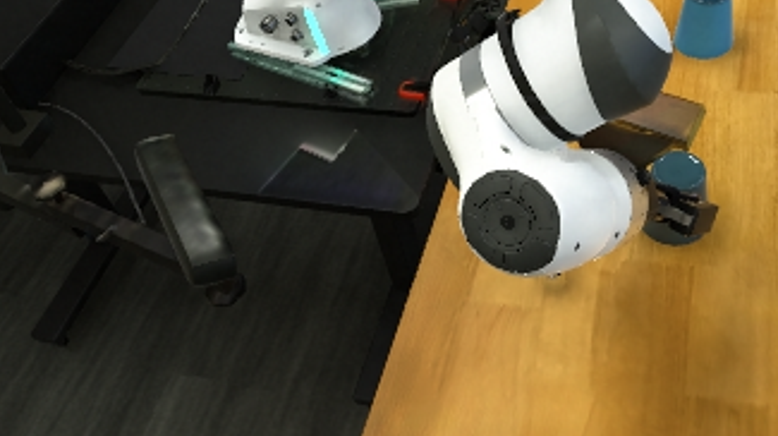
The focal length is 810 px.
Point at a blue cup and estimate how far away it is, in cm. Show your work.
Pixel: (702, 13)
Edge pixels: (678, 19), (731, 19)
Apparent size = 731 − 678 = 53 px
True size ≈ 6.6 cm
Distance = focal length × true size ÷ apparent size = 810 × 6.6 ÷ 53 = 100.9 cm
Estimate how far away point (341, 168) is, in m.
1.09
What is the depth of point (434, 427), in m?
0.80
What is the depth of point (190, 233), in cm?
57.9
